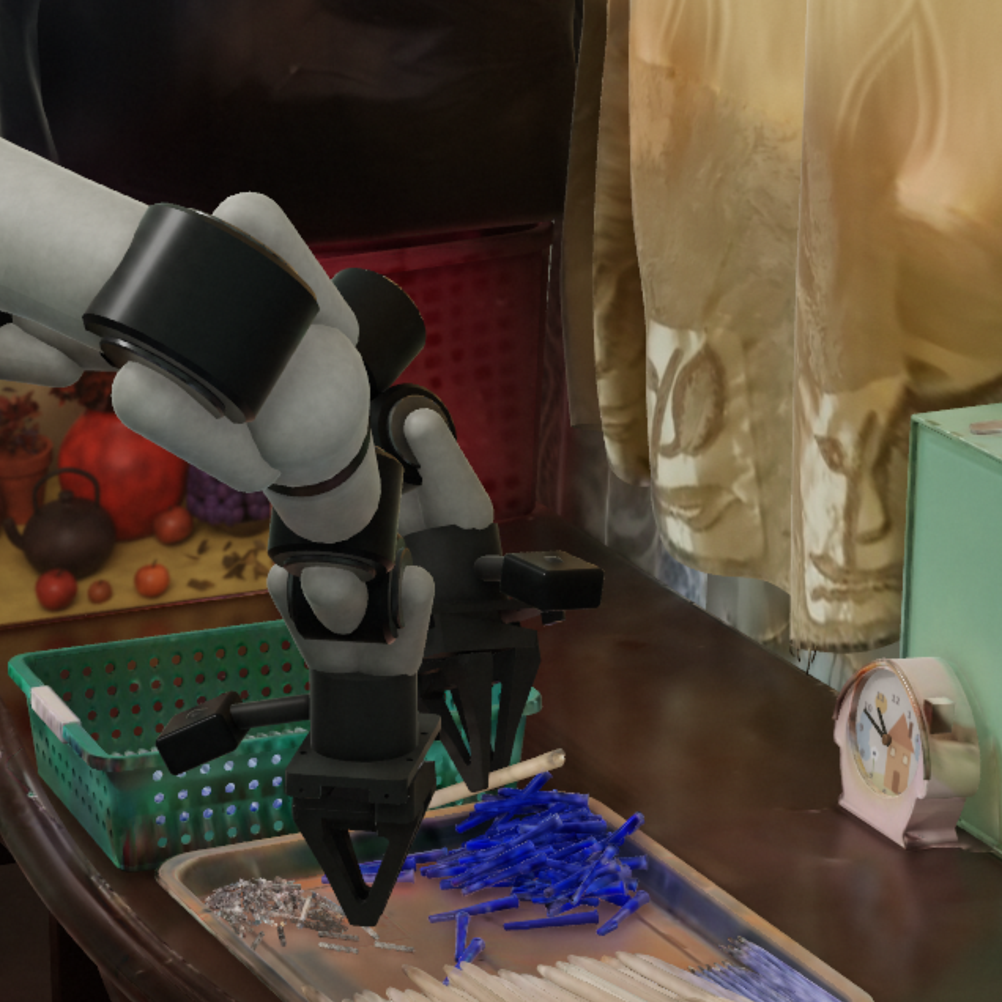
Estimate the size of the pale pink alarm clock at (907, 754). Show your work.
Real size ≈ 11.6 cm
Edge pixels: (900, 658), (914, 847)
Apparent size = √((914 - 900)² + (847 - 658)²) = 190 px
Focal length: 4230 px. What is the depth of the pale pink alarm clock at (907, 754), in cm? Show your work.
Distance from the camera = focal length · real size / apparent size = 4230 · 11.6 / 190 = 258.3 cm
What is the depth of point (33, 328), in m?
2.47
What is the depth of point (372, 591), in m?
2.14
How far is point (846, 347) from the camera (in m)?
2.65
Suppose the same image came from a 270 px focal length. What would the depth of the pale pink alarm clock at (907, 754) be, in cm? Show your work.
Distance from the camera = focal length · real size / apparent size = 270 · 11.6 / 190 = 16.5 cm
